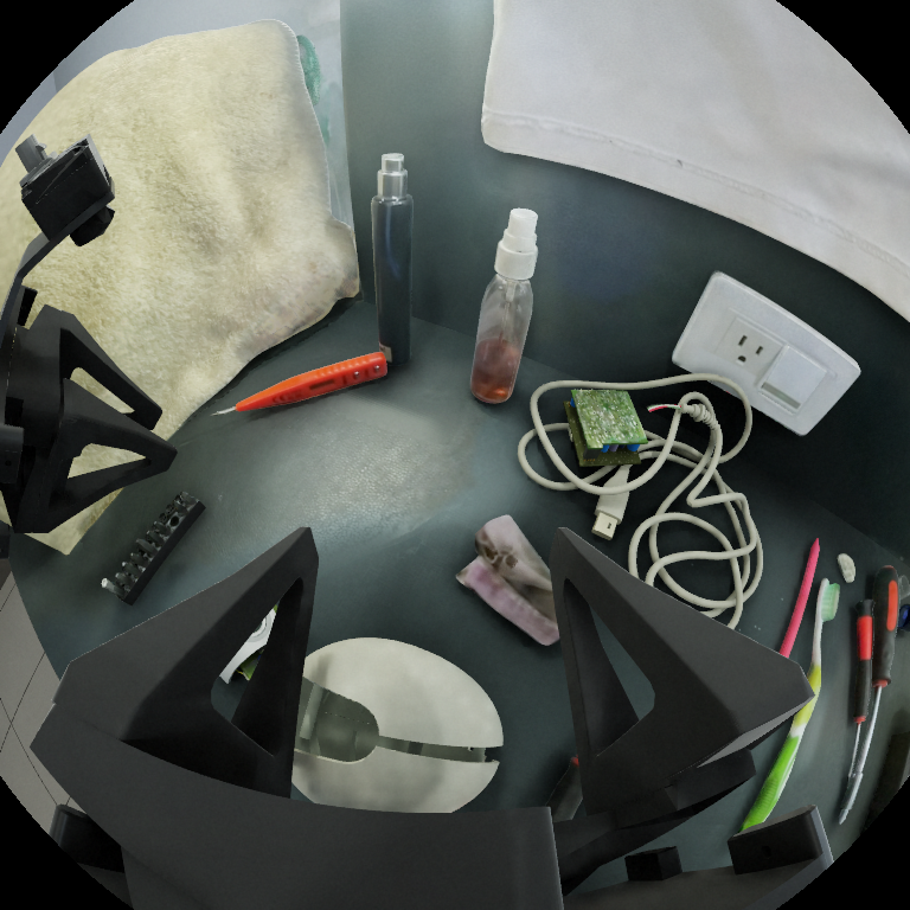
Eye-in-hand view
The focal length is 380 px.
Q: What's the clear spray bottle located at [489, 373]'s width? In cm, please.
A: Maybe 3 centimetres.
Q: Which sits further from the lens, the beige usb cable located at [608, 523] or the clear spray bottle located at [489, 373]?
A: The clear spray bottle is more distant.
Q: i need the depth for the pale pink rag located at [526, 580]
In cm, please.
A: Approximately 18 centimetres.
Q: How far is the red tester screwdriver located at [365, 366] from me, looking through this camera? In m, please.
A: Its depth is about 0.26 metres.
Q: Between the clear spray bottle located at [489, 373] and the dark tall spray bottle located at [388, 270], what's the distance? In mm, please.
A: Roughly 93 millimetres.
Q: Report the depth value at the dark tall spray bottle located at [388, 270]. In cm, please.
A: It's 22 centimetres away.
